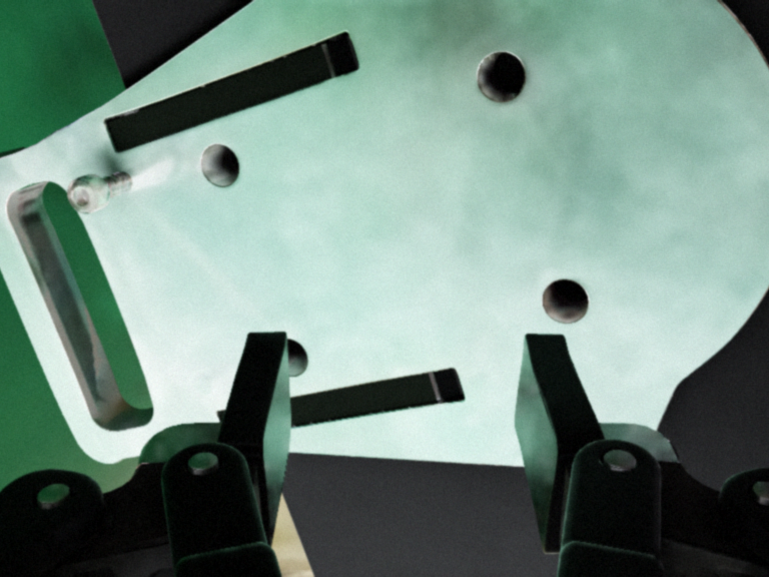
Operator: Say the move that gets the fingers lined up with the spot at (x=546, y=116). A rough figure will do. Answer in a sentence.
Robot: The planar move that aligns the end effector with the spot at (x=546, y=116) is 4 cm right and 2 cm up.
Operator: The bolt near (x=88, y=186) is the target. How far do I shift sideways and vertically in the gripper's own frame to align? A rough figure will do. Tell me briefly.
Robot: Go 10 cm left and 1 cm down.
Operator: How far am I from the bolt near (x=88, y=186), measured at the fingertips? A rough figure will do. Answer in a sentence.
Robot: Distance from the claw tips to the bolt near (x=88, y=186) is estimated at 16 cm.
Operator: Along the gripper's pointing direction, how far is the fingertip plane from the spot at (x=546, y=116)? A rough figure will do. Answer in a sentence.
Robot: Projected onto the approach axis, the distance from the fingertips to the spot at (x=546, y=116) comes to 11 cm.
